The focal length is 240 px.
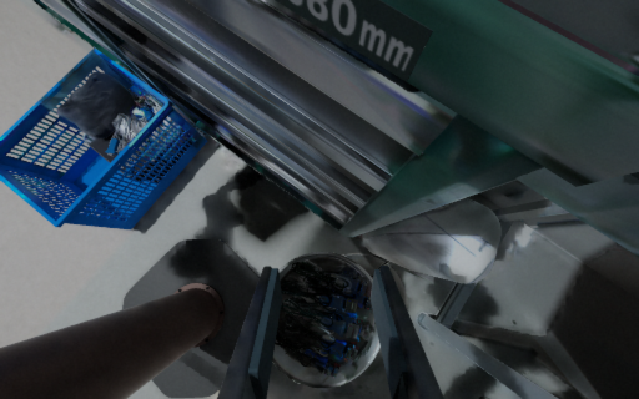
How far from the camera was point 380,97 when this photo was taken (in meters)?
0.115

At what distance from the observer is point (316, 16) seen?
0.102 metres

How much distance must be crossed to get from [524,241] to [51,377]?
1.300 metres

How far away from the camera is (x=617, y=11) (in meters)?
0.065

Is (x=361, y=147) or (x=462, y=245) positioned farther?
(x=462, y=245)

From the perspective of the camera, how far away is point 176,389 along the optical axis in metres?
0.809

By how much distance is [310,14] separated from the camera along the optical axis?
0.103 metres

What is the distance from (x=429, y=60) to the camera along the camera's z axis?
0.087m

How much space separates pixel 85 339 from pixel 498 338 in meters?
1.151

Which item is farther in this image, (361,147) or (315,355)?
(315,355)

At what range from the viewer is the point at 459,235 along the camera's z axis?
508 mm

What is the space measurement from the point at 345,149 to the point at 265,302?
6.38 inches

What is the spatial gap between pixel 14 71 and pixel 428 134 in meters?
1.799

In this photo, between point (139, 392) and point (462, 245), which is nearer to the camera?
point (462, 245)

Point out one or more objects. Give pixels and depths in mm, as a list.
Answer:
- blue basket [94, 177]: 970 mm
- drawer [293, 122]: 238 mm
- adapter [337, 304]: 551 mm

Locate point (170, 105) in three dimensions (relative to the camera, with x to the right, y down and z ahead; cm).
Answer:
(-46.1, -29.1, 74.4)

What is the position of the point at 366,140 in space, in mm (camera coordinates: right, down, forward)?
(37, -47, 191)

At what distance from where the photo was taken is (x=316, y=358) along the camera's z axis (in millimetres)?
546
